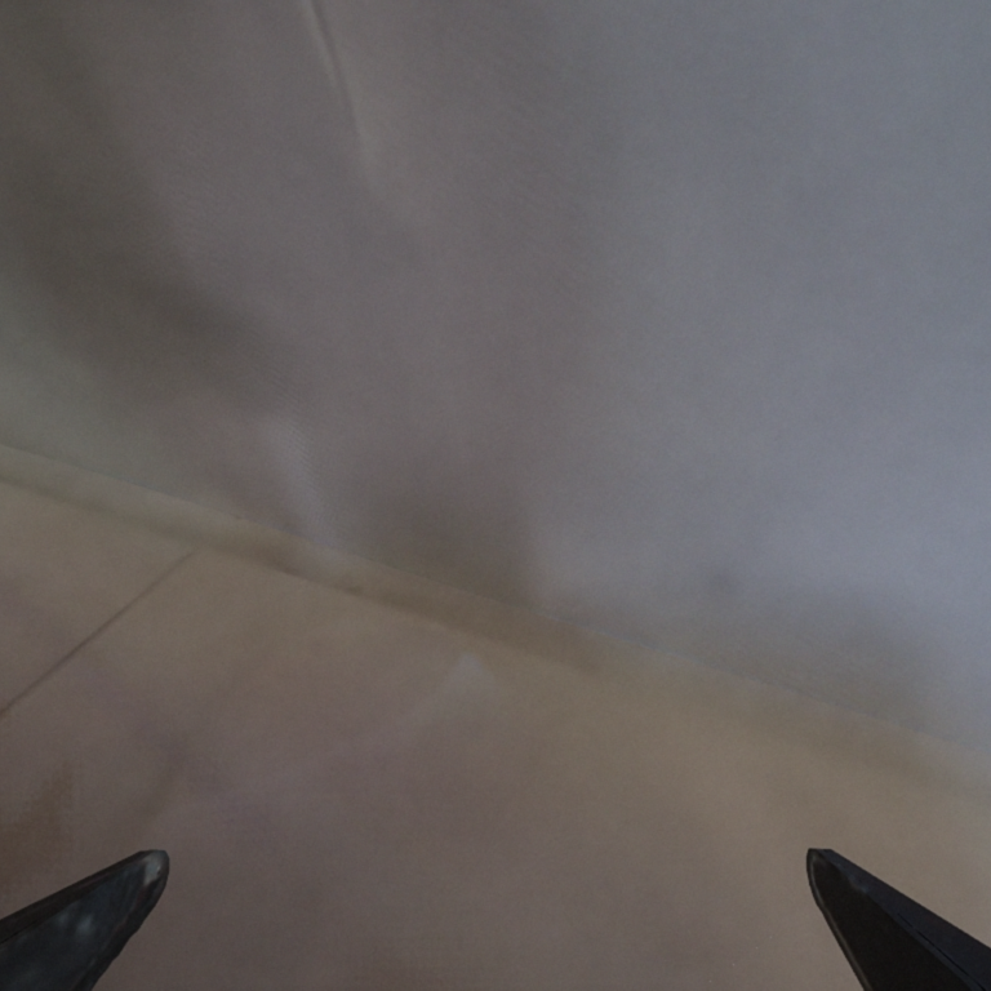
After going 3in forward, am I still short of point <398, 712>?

Yep

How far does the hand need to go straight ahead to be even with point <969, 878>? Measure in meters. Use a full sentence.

The forward distance from the fingertips along the gripper's pointing direction to point <969, 878> is 0.076m.

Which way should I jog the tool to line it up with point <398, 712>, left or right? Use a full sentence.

Relative to my fingers, point <398, 712> is on my left.

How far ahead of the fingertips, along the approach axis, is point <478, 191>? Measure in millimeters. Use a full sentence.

Projected onto the approach axis, the distance from the fingertips to point <478, 191> comes to 43mm.

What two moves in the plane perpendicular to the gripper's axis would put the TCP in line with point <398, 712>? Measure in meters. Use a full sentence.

The sideways and vertical offset from the gripper's axis to point <398, 712> is 0.049m left and 0.027m down.

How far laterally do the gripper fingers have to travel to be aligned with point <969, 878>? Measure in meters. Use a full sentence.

The sideways correction needed to align the end effector with point <969, 878> is 0.148m right.

